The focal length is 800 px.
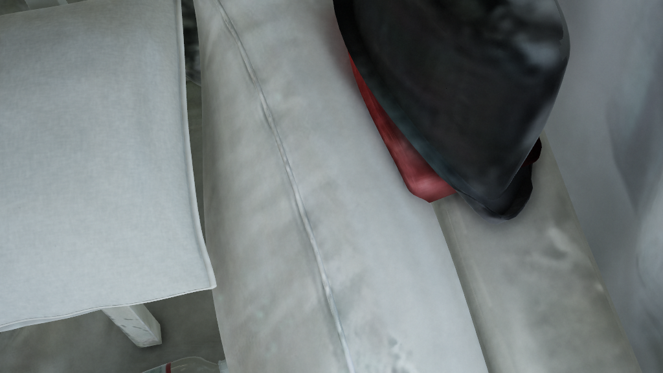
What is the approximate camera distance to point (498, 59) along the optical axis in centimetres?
56.9

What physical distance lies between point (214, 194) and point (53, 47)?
19.2 cm

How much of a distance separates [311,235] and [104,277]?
173mm

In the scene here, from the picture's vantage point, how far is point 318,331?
24.10 inches

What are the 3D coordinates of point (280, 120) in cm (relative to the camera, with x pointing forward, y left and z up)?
(67.6, 4.3, 5.5)

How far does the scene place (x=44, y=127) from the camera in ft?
2.180

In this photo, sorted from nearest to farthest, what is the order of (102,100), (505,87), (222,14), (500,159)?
(505,87)
(500,159)
(102,100)
(222,14)

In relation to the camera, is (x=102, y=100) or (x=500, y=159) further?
(x=102, y=100)

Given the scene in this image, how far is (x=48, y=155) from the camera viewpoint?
2.143ft

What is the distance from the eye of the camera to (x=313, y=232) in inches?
24.91

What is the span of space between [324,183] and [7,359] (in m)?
0.599

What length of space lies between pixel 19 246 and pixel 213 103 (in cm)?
21.6

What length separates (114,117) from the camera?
0.670m

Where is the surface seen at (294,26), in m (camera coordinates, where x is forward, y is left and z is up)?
(0.713, 0.033, 0.142)

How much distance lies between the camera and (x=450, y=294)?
61.0cm

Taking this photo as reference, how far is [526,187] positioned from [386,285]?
155 millimetres

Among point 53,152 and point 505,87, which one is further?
point 53,152

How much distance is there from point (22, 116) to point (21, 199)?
7.4cm

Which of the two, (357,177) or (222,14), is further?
(222,14)

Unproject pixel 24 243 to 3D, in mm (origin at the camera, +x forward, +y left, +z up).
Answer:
(641, 245, -45)

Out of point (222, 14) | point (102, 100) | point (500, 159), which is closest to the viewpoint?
point (500, 159)

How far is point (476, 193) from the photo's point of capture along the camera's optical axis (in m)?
0.646

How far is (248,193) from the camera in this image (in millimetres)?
683
